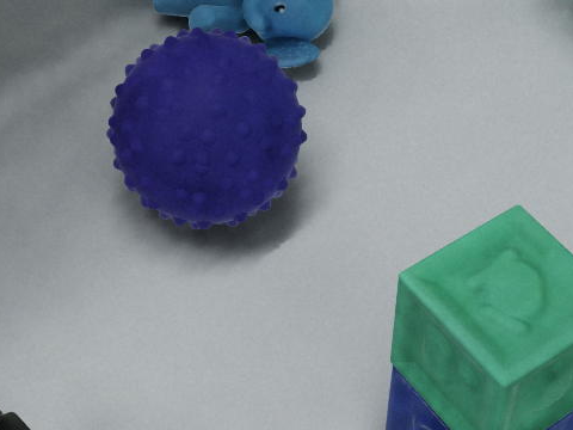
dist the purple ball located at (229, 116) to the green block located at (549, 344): 172 millimeters
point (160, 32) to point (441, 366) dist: 292 millimeters
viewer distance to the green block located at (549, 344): 418 millimeters
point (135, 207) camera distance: 594 millimeters
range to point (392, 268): 572 millimeters
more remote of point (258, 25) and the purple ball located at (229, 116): point (258, 25)
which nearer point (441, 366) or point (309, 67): point (441, 366)
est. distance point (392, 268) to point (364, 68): 124 millimeters
